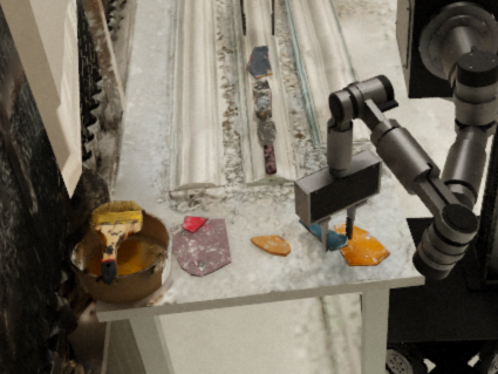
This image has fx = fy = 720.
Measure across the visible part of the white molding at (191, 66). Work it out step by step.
Actual size: about 12.4 cm
Edges: (172, 66), (217, 66)
Size in pixels = 217 - 172 = 45 px
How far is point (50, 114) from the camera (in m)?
1.130
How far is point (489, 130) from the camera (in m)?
1.278
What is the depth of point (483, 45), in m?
1.341
